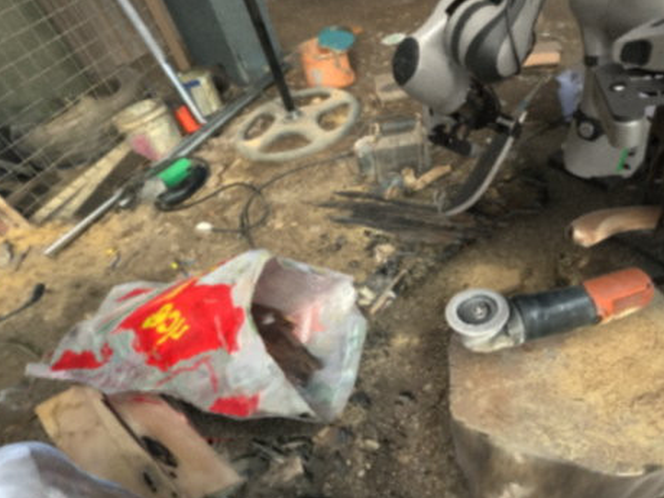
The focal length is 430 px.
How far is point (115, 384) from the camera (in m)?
0.727
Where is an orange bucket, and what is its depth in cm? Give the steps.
Pixel: (327, 68)
Edges: (303, 70), (346, 57)
Size in pixels = sqrt((346 - 303)^2 + (70 - 57)^2) = 45 px
True size: about 16.7 cm
Distance from the camera = focal length * true size / size in pixels = 430 * 16.7 / 45 = 159.6 cm
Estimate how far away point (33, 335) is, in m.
1.011
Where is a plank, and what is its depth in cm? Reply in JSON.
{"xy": [161, 419], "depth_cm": 73.3}
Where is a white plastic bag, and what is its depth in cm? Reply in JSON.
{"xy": [203, 369], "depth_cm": 67.7}
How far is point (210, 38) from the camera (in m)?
1.656
